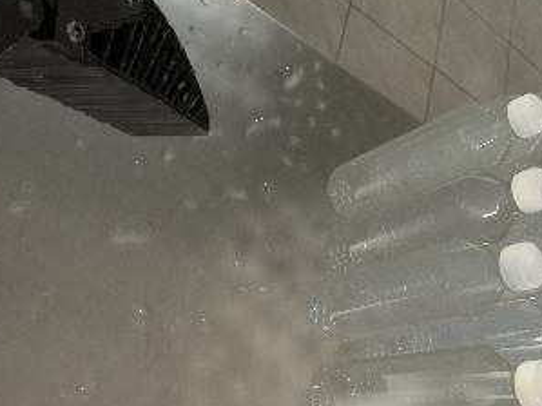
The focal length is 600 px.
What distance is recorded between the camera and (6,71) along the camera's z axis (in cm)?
14.5

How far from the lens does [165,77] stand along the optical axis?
6.52 inches

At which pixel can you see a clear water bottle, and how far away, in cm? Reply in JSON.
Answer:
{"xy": [459, 294], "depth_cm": 37.3}

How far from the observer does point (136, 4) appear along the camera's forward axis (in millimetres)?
153

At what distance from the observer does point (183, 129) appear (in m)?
0.185

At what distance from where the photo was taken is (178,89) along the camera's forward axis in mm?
172

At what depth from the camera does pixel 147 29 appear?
16.2 cm

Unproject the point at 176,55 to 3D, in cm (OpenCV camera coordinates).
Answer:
(-2.4, -4.0, 17.1)

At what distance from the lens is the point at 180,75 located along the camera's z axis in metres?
0.178

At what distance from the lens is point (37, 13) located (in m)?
0.122
